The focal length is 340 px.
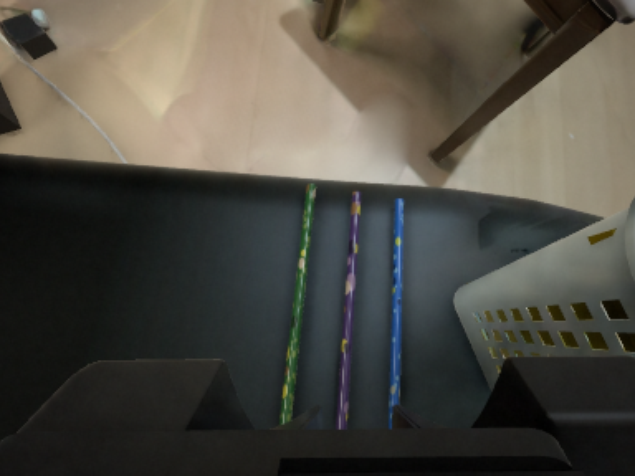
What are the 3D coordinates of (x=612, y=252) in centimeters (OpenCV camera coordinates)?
(10.3, 0.5, 11.0)

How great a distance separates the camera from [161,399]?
43 mm

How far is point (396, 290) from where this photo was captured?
24.3cm

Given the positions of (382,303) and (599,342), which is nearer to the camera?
(599,342)

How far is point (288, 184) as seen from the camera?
28.0 centimetres

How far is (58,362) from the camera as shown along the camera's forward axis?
214 mm

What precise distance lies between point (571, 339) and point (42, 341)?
0.947 feet

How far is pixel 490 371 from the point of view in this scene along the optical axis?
9.01 inches

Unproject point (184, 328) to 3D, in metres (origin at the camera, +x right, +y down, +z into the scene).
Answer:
(-0.083, 0.057, 0.228)

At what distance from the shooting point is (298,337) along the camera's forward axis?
225 mm

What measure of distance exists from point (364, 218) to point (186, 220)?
0.424 feet

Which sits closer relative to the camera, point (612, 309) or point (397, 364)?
point (612, 309)

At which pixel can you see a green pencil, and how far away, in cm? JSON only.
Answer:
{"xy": [308, 207], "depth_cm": 25.2}

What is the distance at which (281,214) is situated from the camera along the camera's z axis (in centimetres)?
26.1

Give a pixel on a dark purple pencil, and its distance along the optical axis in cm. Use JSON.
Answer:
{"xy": [353, 253], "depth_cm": 24.6}

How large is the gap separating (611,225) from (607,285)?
0.023 metres

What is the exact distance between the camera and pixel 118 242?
23.8 centimetres

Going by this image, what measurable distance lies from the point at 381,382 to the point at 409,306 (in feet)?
0.187

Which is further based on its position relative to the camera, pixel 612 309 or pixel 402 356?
pixel 402 356
